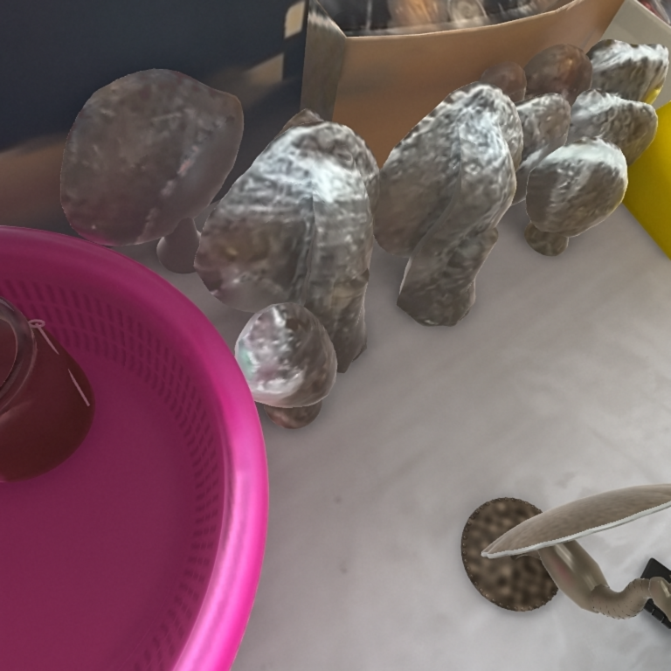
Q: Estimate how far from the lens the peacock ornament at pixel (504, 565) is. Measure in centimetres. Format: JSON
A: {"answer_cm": 29.0}
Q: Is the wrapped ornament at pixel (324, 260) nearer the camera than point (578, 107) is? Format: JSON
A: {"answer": true}
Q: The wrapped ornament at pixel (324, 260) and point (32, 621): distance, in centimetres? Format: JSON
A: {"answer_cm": 25.4}
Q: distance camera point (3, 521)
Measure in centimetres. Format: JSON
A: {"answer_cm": 26.6}
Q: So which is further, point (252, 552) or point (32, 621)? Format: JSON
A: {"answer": "point (32, 621)"}
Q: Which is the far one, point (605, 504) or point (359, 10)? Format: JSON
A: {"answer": "point (359, 10)"}
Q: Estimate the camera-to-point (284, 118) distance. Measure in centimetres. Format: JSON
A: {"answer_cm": 38.4}
